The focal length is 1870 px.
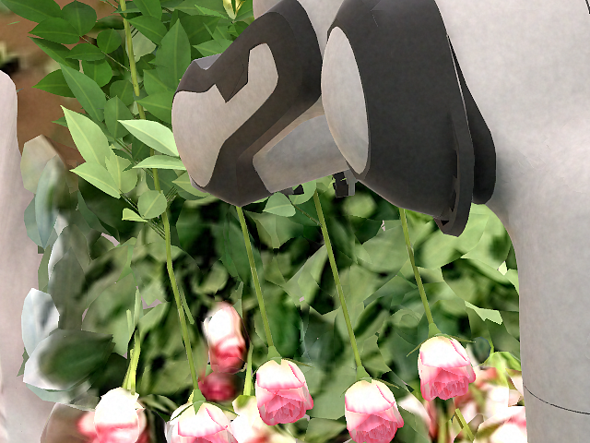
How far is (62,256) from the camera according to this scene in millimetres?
1590

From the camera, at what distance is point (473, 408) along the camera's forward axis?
55.62 inches

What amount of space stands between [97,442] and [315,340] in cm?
19.3

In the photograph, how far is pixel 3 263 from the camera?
156.9cm

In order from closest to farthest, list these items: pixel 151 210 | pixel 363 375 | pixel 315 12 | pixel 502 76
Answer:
pixel 502 76, pixel 315 12, pixel 363 375, pixel 151 210

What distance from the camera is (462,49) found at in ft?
2.631

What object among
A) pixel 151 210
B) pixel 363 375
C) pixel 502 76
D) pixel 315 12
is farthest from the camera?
pixel 151 210

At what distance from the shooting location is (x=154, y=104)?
149.6 cm

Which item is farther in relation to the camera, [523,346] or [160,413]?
[160,413]

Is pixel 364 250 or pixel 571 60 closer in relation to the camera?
pixel 571 60

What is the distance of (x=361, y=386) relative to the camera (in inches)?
52.66

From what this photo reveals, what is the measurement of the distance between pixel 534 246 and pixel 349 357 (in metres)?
0.686

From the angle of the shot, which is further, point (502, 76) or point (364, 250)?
point (364, 250)

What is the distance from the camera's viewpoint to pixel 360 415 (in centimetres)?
132.7

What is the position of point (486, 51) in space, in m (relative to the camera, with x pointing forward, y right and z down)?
(0.801, 0.082, -0.073)

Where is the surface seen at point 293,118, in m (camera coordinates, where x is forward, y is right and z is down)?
(1.081, -0.001, -0.059)

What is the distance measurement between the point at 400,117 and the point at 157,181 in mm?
689

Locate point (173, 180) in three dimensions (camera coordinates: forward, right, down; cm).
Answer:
(147.2, -9.5, -3.2)

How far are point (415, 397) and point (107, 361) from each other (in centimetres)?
27.0

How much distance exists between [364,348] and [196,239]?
0.535ft

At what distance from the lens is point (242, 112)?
3.672 ft

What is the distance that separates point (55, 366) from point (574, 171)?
2.649 ft

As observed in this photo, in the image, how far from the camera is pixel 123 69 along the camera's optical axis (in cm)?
164.0
